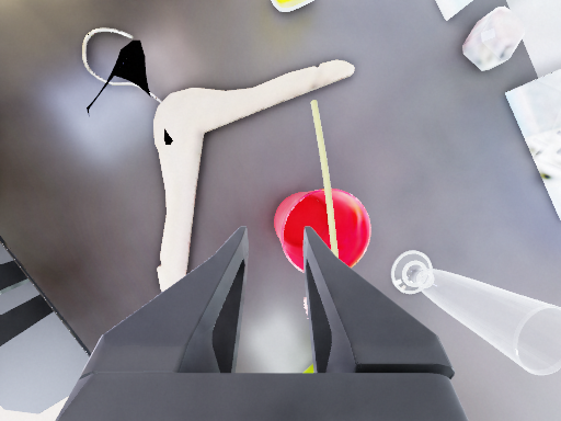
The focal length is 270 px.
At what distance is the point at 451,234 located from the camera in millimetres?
333

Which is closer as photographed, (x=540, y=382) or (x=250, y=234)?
(x=250, y=234)

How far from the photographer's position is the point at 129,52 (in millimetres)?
14

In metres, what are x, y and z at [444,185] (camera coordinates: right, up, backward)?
(0.195, 0.029, -0.327)

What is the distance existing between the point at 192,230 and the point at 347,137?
7.81 inches

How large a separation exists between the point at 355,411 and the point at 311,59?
0.316 metres

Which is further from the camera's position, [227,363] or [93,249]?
[93,249]

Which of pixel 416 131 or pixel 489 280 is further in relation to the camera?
pixel 489 280

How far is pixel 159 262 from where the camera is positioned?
291mm

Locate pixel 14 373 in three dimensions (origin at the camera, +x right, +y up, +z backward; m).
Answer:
(-0.720, -0.441, -0.745)

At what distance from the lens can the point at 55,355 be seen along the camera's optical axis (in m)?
0.755

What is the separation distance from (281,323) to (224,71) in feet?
0.921

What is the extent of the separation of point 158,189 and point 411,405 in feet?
0.938

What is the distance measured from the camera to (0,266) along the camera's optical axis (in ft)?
1.903

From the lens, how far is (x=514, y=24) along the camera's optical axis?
0.922 feet

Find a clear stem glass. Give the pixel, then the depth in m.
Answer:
(525, 317), 0.180 m

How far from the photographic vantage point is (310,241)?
10.6 centimetres

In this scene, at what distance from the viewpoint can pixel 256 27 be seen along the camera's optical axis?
0.932 feet

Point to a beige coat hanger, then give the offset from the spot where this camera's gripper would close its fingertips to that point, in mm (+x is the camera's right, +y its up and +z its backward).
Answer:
[179, 177], offset (-100, 46, -148)
